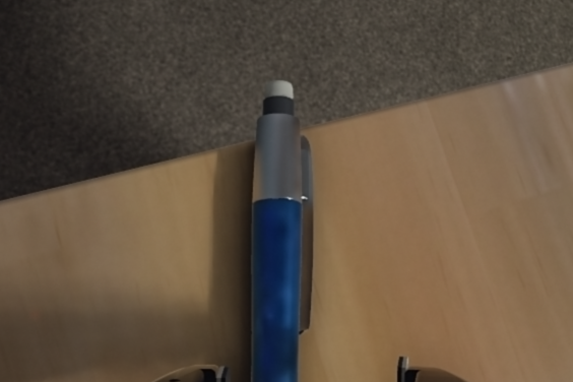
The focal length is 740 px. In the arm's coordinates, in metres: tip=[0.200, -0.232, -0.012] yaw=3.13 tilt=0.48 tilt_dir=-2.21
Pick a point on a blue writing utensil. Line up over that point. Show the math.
Blue writing utensil: at (285, 270)
Where the gripper would land: (280, 376)
Gap right in the image ≈ 0.001 m
Gap up in the image ≈ 0.021 m
Image right, in the arm's axes = (cos(yaw), sin(yaw)) = (cos(3.13), sin(3.13)) = (-1.000, 0.012)
Image up, in the arm's axes = (-sin(yaw), cos(yaw)) = (-0.012, -1.000)
Move = gap right × image right + gap up × image up = 0.001 × (-1.000, 0.012) + 0.021 × (-0.012, -1.000) = (-0.001, -0.021) m
Goal = tip + move = (0.200, -0.232) + (-0.001, -0.021) = (0.199, -0.253) m
Length of the move = √((-0.001)² + (-0.021)²) = 0.021 m
Lined up to begin with (within 0.02 m)? 0.021 ≥ 0.02, so no
